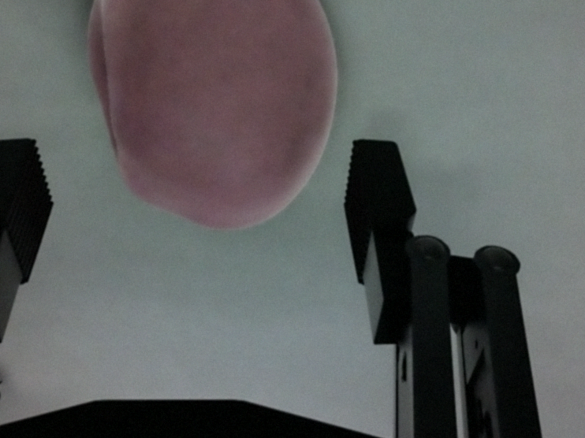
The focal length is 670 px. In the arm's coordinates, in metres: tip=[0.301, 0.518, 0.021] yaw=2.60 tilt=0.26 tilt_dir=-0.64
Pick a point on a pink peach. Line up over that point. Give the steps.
Pink peach: pixel (205, 9)
Going straight down, the gripper lands at: (201, 174)
Offset right in the picture ≈ -0.001 m
Offset up in the picture ≈ 0.029 m
Picture right, in the arm's axes = (cos(yaw), sin(yaw)) = (cos(2.60), sin(2.60)) = (-0.857, 0.516)
Picture up, in the arm's axes = (-sin(yaw), cos(yaw)) = (-0.516, -0.857)
Move = offset right × picture right + offset up × picture up = -0.001 × (-0.857, 0.516) + 0.029 × (-0.516, -0.857) = (-0.014, -0.025) m
Goal = tip + move = (0.301, 0.518) + (-0.014, -0.025) = (0.287, 0.493) m
Distance to move = √((-0.014)² + (-0.025)²) = 0.029 m
Lined up already (within 0.02 m)? 0.029 ≥ 0.02, so no
